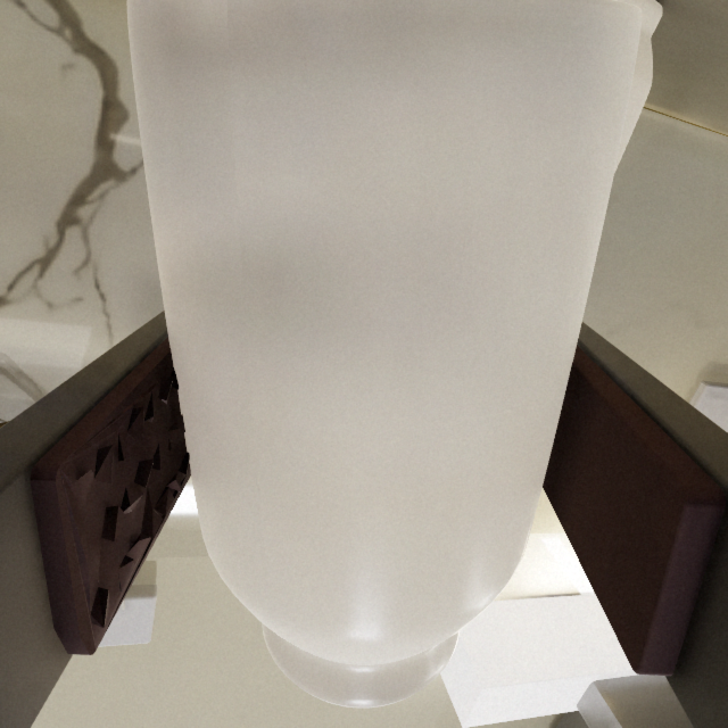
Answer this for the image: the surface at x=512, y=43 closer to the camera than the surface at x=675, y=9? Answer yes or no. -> yes
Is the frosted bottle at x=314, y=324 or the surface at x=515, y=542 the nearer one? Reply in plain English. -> Closer: the frosted bottle at x=314, y=324
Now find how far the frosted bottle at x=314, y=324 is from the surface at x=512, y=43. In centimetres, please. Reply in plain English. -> They're about 2.7 centimetres apart.
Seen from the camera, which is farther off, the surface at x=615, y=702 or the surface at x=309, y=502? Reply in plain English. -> The surface at x=615, y=702, I'd say.
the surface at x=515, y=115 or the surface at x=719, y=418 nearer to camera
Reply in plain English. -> Closer: the surface at x=515, y=115
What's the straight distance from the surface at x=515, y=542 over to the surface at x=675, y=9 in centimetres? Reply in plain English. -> Around 26.8 centimetres, point to point.
